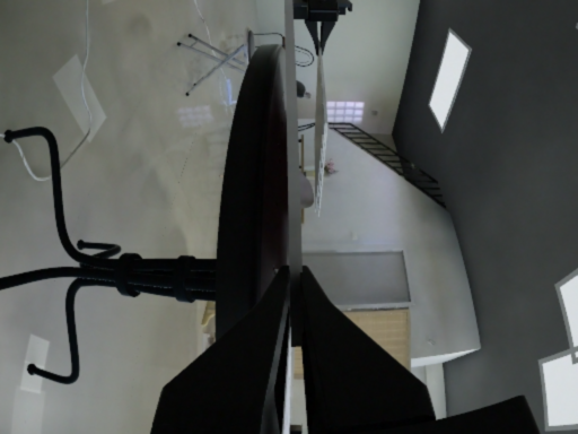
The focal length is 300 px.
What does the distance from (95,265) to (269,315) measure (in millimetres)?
557

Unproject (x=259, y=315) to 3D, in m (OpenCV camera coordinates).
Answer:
(-0.008, 0.025, 0.074)

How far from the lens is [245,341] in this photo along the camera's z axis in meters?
0.06

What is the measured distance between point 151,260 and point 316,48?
46.5 cm

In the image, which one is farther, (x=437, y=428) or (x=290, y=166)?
(x=290, y=166)

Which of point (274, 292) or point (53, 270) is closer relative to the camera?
point (274, 292)

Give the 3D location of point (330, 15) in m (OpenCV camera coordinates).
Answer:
(0.055, -0.269, 0.333)

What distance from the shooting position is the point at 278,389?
0.09m

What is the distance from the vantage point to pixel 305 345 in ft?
0.32

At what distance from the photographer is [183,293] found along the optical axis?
1.477 feet

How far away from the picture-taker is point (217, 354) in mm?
57

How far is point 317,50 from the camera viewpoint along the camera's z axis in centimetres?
45.7

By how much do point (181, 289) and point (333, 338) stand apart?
43.6 centimetres

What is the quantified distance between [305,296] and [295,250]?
25 mm

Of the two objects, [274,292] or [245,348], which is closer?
[245,348]

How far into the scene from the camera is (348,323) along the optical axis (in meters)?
0.07

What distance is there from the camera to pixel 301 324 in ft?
0.33
